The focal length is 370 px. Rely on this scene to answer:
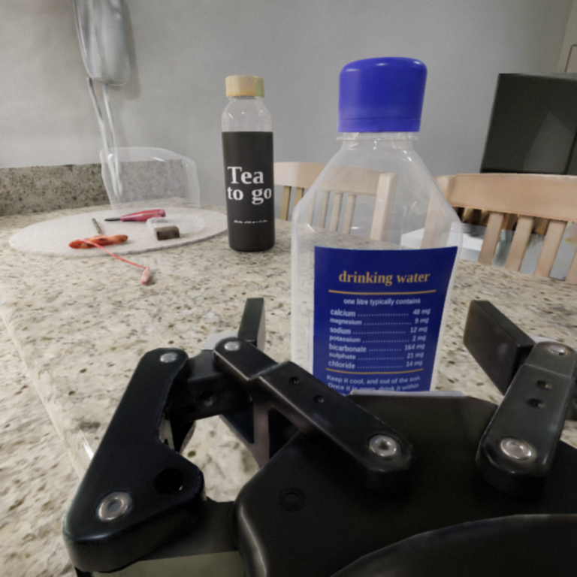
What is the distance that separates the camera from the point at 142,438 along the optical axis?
0.258 ft

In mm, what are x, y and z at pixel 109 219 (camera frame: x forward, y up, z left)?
(713, 134, 350)

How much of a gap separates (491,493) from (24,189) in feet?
3.302

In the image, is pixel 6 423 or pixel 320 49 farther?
pixel 320 49

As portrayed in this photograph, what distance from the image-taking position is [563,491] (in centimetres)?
7.0

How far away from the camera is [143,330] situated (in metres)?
0.323

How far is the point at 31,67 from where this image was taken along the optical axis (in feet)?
2.555

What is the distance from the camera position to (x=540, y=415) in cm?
7.9

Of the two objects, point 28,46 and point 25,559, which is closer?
point 25,559

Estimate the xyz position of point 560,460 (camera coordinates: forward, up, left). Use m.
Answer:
(0.077, -0.036, -0.057)

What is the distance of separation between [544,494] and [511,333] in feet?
0.222

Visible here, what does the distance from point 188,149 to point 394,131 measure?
3.461 ft

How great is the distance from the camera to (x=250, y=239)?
0.525 metres

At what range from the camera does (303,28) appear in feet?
3.980

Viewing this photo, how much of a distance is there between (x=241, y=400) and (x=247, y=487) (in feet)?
0.147

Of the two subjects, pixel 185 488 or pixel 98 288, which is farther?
pixel 98 288

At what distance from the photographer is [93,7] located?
2.587 feet
